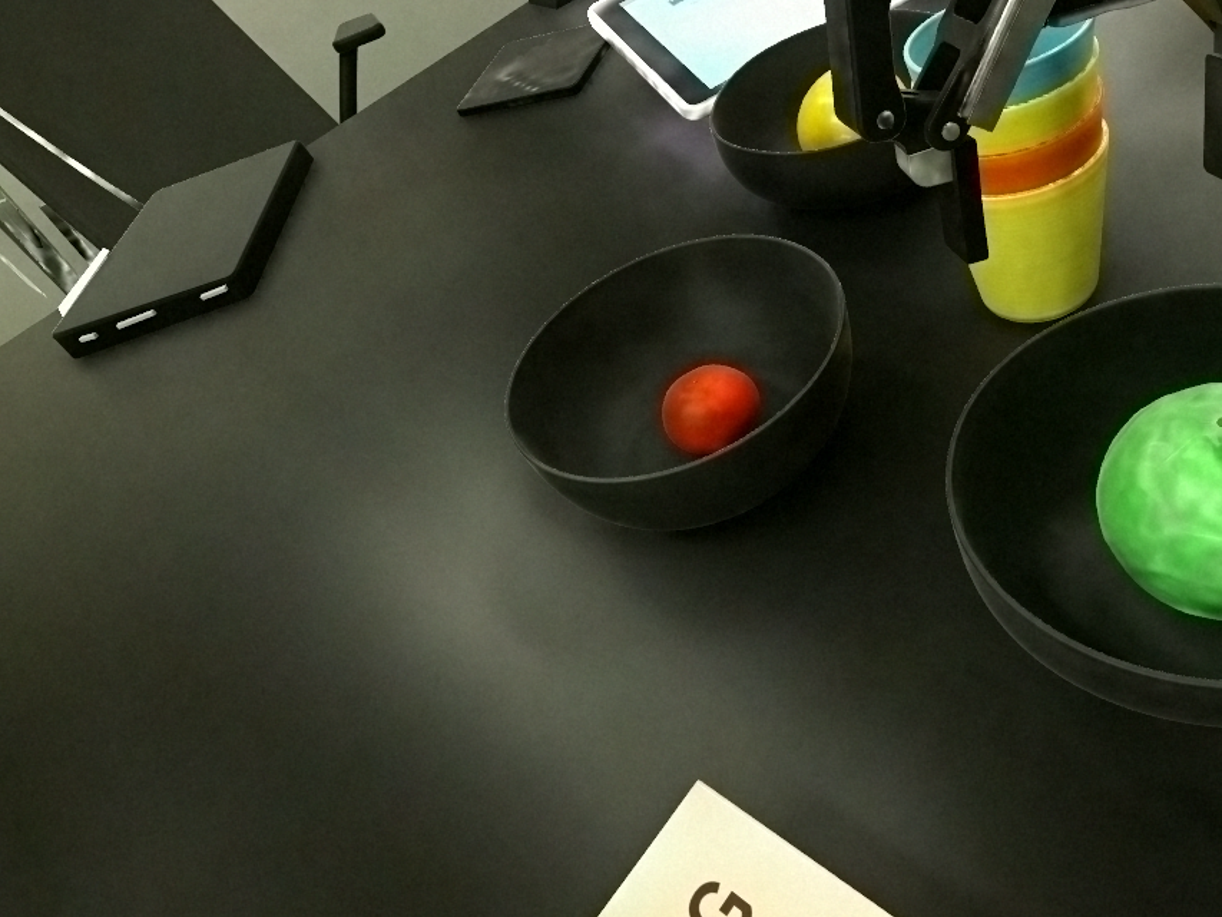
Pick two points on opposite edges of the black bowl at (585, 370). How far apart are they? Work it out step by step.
Actual size ≈ 16.5 cm
Opposite edges: (530, 465), (846, 307)
Size in pixels = √((846 - 530)² + (465 - 307)²) = 353 px
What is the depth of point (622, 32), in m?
0.781
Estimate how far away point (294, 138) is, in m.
1.528
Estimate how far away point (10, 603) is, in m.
0.608
